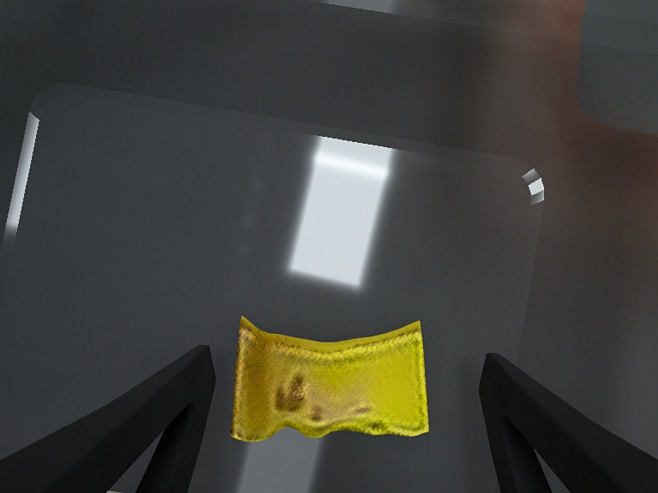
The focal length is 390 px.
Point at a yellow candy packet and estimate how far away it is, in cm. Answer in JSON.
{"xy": [308, 400], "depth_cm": 11.0}
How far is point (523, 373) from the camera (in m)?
0.088
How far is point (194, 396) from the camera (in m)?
0.096
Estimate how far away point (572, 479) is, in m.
0.064
